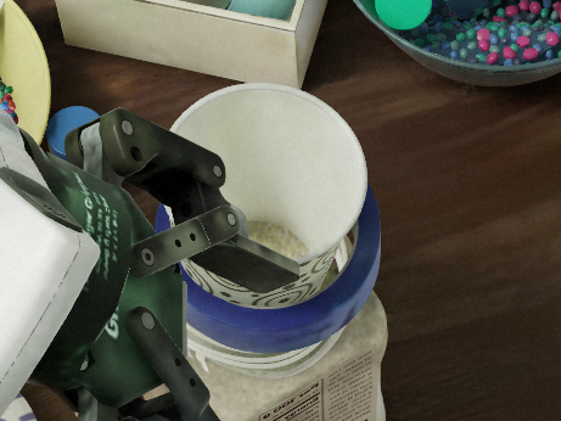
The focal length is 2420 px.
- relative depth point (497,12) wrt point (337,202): 25.4 centimetres
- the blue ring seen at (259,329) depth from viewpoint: 102.6 centimetres
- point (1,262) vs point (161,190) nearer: point (1,262)
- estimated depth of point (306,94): 101.9 centimetres
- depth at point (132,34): 127.6 centimetres
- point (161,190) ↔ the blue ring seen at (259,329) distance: 14.6 centimetres
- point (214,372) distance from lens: 107.0 centimetres
